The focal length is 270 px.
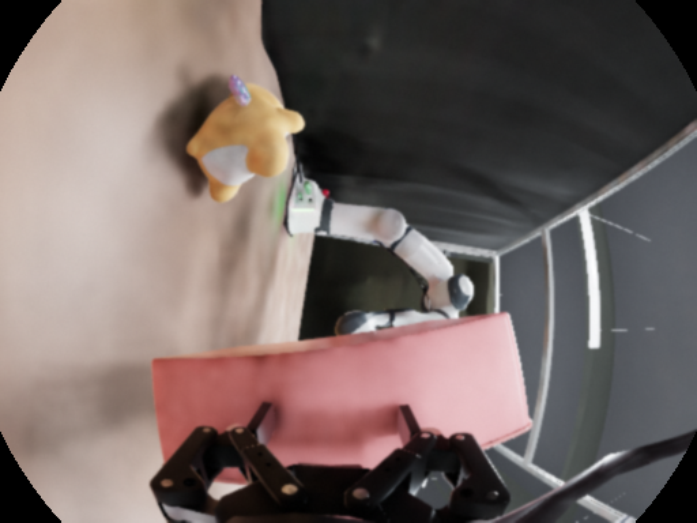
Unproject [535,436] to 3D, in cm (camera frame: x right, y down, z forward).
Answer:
(85.7, 80.1, 82.4)

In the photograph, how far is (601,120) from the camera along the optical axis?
1.404ft

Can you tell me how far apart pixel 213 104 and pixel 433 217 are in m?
1.124

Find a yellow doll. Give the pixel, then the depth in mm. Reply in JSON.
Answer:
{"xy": [256, 138], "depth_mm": 288}

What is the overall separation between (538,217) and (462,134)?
2.314ft

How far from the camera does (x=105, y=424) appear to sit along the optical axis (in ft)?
0.544

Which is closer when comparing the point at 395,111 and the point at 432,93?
the point at 432,93

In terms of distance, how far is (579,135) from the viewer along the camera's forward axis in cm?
51.8

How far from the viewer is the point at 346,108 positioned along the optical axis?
653 millimetres

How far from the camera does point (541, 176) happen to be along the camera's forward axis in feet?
2.464

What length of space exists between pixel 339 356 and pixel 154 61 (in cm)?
35.5

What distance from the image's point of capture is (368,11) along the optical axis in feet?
1.169

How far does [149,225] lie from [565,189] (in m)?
1.235

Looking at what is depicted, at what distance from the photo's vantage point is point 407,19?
363 mm

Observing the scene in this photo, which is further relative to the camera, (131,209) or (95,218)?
(131,209)

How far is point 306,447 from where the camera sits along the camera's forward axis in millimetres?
153

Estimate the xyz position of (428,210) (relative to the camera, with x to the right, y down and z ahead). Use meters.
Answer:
(0.375, -0.241, 1.207)

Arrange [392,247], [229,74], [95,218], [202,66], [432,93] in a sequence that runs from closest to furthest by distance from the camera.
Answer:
[95,218] < [202,66] < [229,74] < [432,93] < [392,247]
